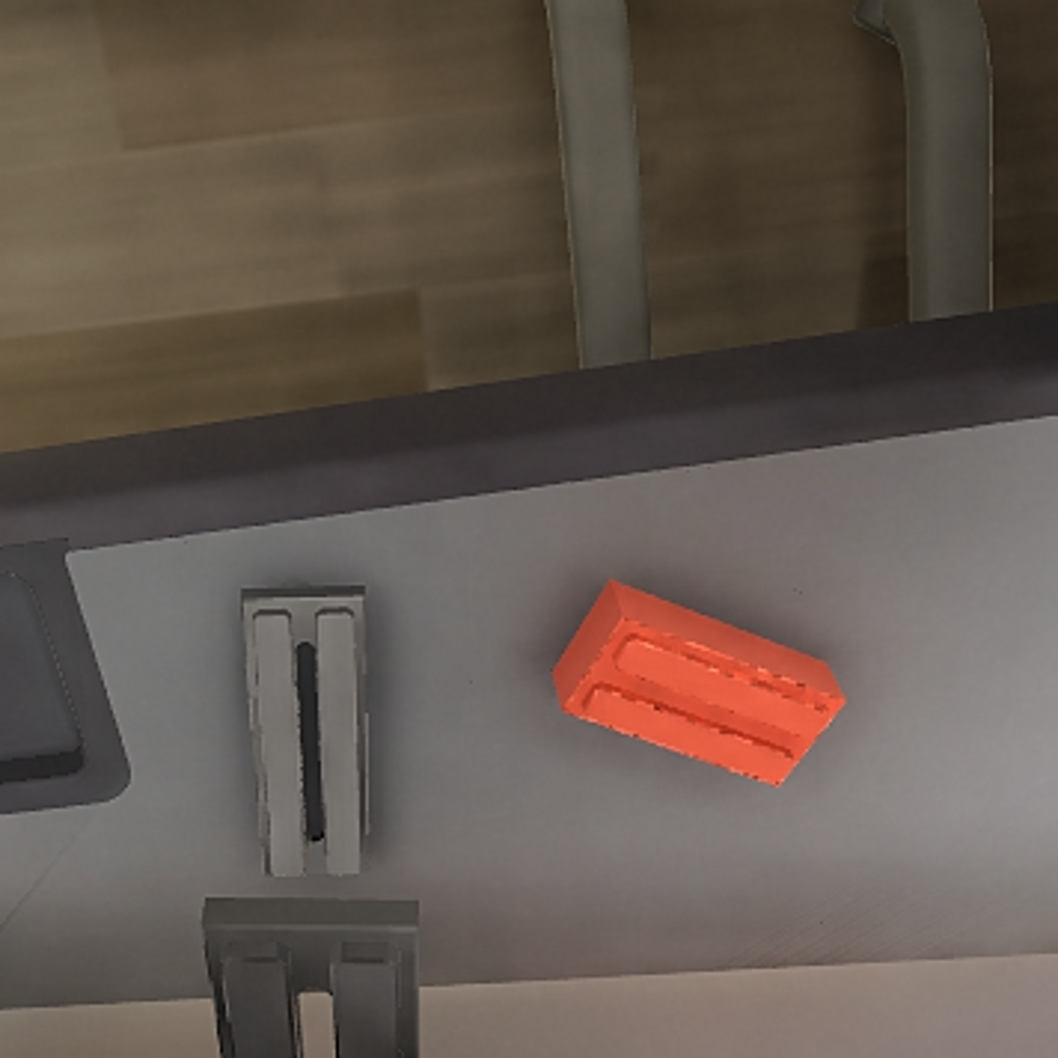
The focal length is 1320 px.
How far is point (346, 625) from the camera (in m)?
0.168
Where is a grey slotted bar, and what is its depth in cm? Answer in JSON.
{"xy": [265, 1056], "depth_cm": 10.1}
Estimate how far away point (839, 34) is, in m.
0.699
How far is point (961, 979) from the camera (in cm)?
20.6
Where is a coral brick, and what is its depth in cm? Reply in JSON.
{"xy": [628, 634], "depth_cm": 16.4}
